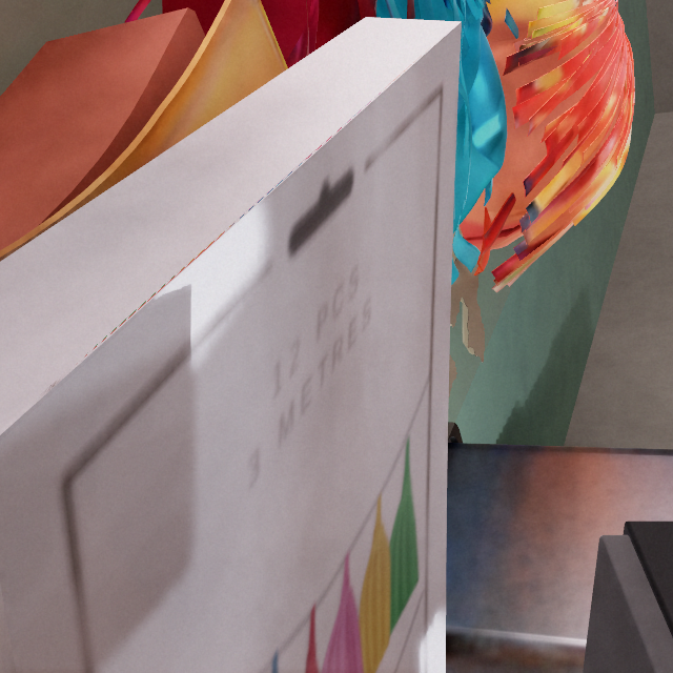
Give the end-effector-frame move to the surface at (361,350), all three parts. Use millimetres. Say it as you would aloud.
Right fourteen millimetres, up four millimetres and forward sixty-five millimetres
In 3D, how far are the fingertips from the surface at (267,530)? Use millimetres. Say it as you would aloud.
Thirty millimetres
How far ahead, along the approach direction, is the surface at (416,312) from the gripper fingers? Use millimetres. Say it as you would aloud.
Ninety-six millimetres
Which side would I find the surface at (416,312) on relative to my fingers, left or right?
Right
